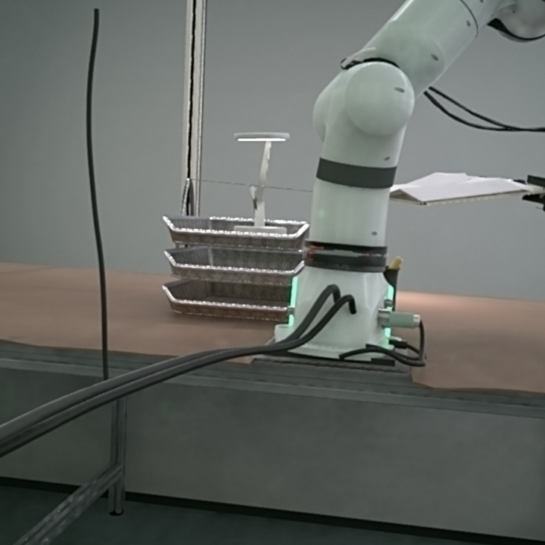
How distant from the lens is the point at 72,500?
183.7cm

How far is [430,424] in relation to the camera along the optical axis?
79.47 inches

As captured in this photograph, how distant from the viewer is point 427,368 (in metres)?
0.901

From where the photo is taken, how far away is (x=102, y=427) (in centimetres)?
218.6

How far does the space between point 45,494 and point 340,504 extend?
0.955 m

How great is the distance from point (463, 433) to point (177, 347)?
1.305 m

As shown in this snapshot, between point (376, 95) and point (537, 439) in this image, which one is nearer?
point (376, 95)

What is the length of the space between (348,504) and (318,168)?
1.398m

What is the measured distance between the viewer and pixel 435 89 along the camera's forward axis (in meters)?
1.030

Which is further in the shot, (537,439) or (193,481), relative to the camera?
(193,481)

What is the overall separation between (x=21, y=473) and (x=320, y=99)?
1764mm

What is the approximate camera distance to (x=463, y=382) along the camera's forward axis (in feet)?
2.732

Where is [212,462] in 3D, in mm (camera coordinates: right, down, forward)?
(-186, 587, 2135)

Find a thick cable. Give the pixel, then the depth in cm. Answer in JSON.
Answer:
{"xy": [73, 414], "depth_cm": 54.5}

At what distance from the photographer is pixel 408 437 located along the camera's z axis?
203.2 centimetres

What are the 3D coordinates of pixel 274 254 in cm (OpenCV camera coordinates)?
(0.5, -4.0, 155.4)

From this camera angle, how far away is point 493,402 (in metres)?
0.901

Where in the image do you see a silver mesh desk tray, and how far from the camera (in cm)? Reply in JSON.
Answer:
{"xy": [209, 279], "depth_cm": 124.2}

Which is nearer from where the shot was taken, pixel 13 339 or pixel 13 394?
pixel 13 339
